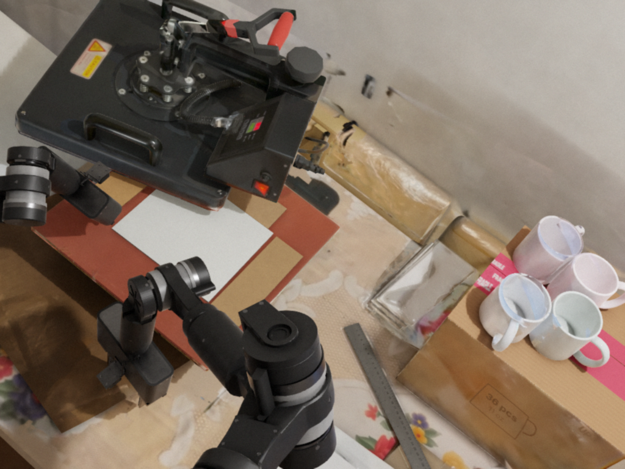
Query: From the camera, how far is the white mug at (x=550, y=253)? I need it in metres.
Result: 1.28 m
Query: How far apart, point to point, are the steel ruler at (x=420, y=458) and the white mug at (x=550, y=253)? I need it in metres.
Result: 0.43 m
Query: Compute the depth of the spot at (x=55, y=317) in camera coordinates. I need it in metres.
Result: 1.37 m
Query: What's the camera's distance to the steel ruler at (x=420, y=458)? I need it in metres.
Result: 1.39 m
